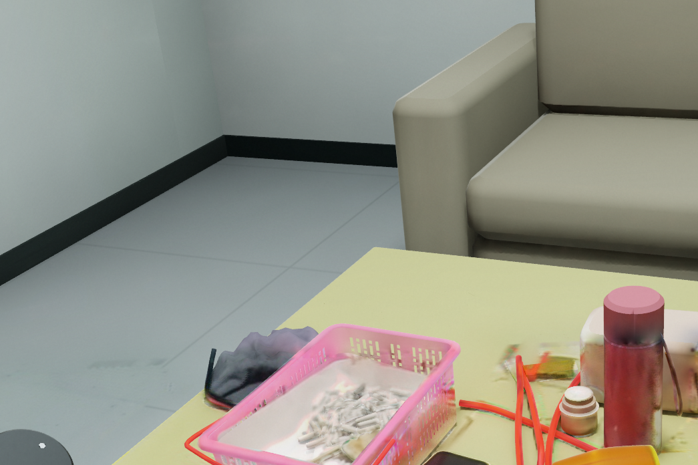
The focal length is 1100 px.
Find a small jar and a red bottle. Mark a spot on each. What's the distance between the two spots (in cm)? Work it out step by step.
Small jar: at (588, 416), depth ≈ 141.1 cm
Red bottle: at (643, 392), depth ≈ 132.1 cm
Offset in the image plane ≈ 6.3 cm
Depth offset = 141.1 - 132.1 = 9.0 cm
Straight-line distance = √(offset in the image plane² + depth offset²) = √(6.3² + 9.0²) = 11.0 cm
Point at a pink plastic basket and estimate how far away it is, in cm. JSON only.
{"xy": [267, 450], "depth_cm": 138.5}
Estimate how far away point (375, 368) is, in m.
1.511
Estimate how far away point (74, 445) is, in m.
2.452
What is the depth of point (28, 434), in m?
0.746
